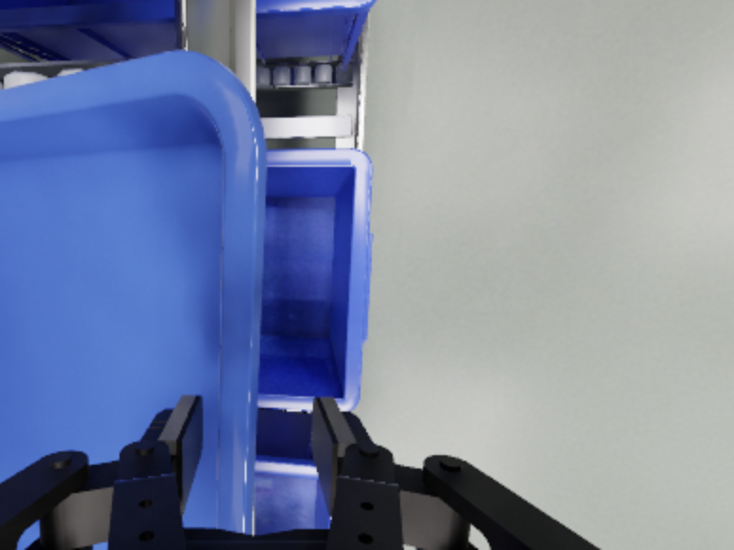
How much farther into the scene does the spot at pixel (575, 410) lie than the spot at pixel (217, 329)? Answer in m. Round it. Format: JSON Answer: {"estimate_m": 0.79}
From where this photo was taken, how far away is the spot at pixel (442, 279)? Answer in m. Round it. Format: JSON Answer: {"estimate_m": 0.95}
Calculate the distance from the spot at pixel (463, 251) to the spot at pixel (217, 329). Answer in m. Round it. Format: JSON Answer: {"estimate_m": 0.81}
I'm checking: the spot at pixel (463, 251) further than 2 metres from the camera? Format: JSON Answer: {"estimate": false}
